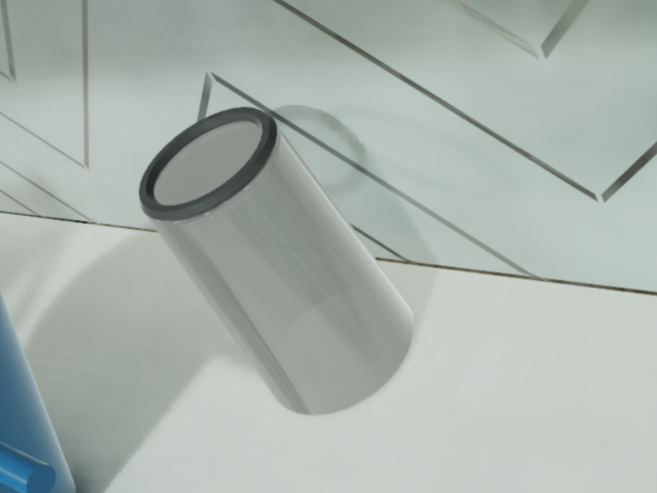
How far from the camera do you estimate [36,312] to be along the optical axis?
523 millimetres

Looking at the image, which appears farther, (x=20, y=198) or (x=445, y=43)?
(x=20, y=198)

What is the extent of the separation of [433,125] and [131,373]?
201 millimetres

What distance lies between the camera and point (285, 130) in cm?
38.1

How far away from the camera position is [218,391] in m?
0.407

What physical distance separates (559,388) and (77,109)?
0.891 feet

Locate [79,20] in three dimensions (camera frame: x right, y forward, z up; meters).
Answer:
(-0.106, 0.398, 0.096)

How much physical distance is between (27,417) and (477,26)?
0.710ft

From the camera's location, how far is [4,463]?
0.272 meters

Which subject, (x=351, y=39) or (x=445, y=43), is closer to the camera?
(x=445, y=43)

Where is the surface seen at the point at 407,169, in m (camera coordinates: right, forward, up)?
(0.030, 0.358, 0.029)

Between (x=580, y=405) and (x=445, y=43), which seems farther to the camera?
(x=580, y=405)

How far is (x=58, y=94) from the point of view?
18.14 inches

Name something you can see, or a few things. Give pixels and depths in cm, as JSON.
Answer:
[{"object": "tumbler", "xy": [270, 212], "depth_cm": 31.5}]

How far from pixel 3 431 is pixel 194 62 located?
15.9 centimetres

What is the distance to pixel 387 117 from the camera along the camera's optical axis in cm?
34.0

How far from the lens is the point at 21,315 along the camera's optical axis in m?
0.529

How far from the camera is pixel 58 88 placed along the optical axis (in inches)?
17.96
